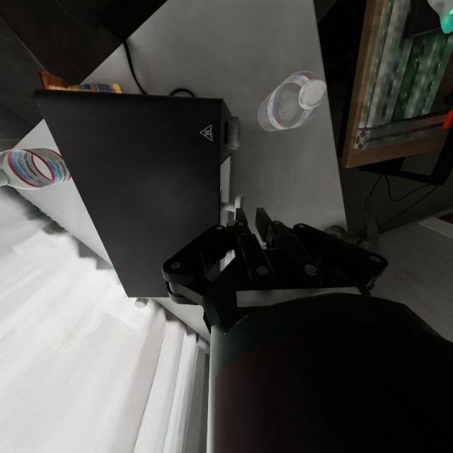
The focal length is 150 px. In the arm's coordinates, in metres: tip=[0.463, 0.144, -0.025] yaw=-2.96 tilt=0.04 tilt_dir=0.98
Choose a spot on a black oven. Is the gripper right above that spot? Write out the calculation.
Black oven: at (140, 177)
Where the gripper would land: (242, 197)
Gap right in the image ≈ -0.141 m
Gap up in the image ≈ 0.029 m
Image right, in the arm's axes = (cos(yaw), sin(yaw)) = (cos(-2.96), sin(-2.96)) = (-0.984, -0.181)
Image up, in the arm's axes = (-sin(yaw), cos(yaw)) = (0.181, -0.984)
Move = gap right × image right + gap up × image up = -0.141 × (-0.984, -0.181) + 0.029 × (0.181, -0.984) = (0.144, -0.003) m
New position = tip + move = (0.463, 0.144) + (0.144, -0.003) = (0.607, 0.141) m
Length of the move = √(0.144² + (-0.003)²) = 0.144 m
Lined up (within 0.02 m)? 0.144 ≥ 0.02, so no
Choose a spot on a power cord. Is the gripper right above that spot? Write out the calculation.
Power cord: at (125, 44)
Where the gripper would land: (242, 197)
Gap right in the image ≈ -0.205 m
Gap up in the image ≈ 0.221 m
Image right, in the arm's axes = (cos(yaw), sin(yaw)) = (cos(-2.96), sin(-2.96)) = (-0.984, -0.181)
Image up, in the arm's axes = (-sin(yaw), cos(yaw)) = (0.181, -0.984)
Move = gap right × image right + gap up × image up = -0.205 × (-0.984, -0.181) + 0.221 × (0.181, -0.984) = (0.242, -0.180) m
New position = tip + move = (0.463, 0.144) + (0.242, -0.180) = (0.705, -0.036) m
Length of the move = √(0.242² + (-0.180)²) = 0.302 m
Lined up (within 0.02 m)? 0.302 ≥ 0.02, so no
